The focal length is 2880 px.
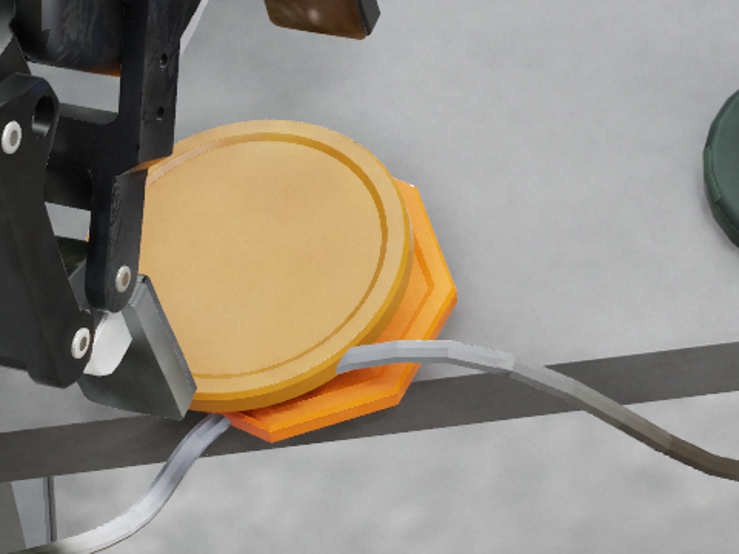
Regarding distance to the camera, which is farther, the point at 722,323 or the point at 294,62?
the point at 294,62

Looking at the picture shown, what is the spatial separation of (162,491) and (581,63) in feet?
0.433

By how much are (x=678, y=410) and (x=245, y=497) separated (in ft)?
0.770

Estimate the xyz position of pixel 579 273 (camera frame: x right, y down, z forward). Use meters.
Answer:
(0.043, -0.001, 0.585)

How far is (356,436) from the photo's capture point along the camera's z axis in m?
0.591

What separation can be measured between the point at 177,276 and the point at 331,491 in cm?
94.7

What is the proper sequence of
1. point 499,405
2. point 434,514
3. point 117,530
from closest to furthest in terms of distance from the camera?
point 117,530 → point 499,405 → point 434,514

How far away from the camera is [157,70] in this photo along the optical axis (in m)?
0.475

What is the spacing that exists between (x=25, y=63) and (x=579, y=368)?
0.164 metres

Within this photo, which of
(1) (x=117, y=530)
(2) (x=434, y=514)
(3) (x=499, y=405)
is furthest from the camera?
(2) (x=434, y=514)

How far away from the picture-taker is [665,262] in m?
0.585

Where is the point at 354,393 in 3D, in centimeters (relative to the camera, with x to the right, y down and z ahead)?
(-0.3, 2.3, 56.7)

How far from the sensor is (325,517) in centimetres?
150.6

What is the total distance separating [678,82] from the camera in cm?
60.8

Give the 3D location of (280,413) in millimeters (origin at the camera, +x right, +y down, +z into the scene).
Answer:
(-17, 27, 565)

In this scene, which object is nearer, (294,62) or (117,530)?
(117,530)

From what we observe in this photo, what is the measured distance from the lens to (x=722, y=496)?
1.506 metres

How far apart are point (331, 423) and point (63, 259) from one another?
101 millimetres

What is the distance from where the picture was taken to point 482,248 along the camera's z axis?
589 mm

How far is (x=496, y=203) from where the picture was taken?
59.5cm

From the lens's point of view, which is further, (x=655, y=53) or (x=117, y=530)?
(x=655, y=53)

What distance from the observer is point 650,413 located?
153.3 centimetres

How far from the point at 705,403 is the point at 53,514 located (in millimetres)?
358
